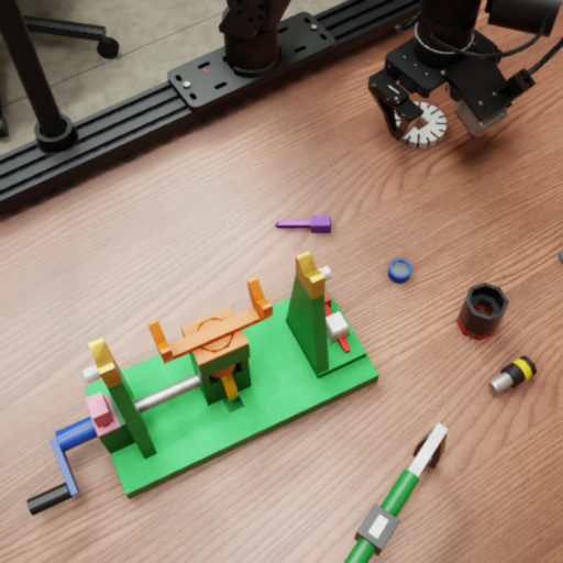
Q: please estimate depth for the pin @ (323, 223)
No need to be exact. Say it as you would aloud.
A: seventy-seven centimetres
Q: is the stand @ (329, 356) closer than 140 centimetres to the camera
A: yes
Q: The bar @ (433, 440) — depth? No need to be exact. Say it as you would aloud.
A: fifty-eight centimetres
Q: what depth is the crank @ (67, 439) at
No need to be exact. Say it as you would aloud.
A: sixty-one centimetres
